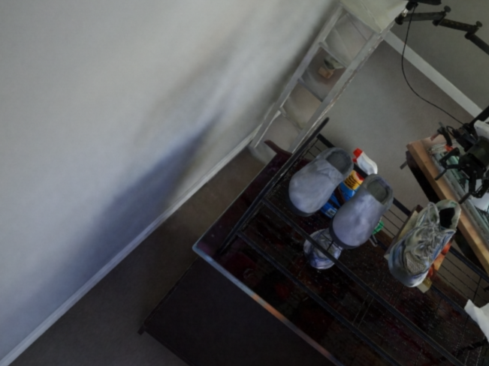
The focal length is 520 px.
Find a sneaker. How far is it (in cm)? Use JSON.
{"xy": [416, 258], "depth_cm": 123.6}
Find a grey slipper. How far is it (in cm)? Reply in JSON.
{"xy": [375, 196], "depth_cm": 134.4}
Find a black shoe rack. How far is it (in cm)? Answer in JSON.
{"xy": [445, 353], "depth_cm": 121.5}
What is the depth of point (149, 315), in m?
1.926
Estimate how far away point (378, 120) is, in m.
3.358
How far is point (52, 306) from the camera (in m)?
1.743
